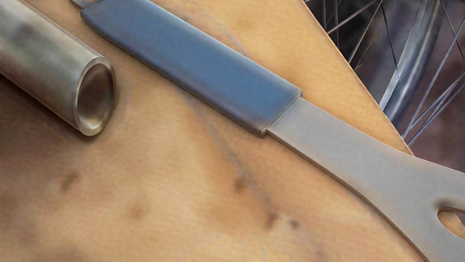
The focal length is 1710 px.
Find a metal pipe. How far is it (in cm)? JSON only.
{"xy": [81, 69], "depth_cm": 54.3}
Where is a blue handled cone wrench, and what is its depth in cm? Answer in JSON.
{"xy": [413, 203], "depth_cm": 53.1}
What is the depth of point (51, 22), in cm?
56.0
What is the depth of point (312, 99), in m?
0.561
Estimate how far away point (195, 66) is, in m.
0.566
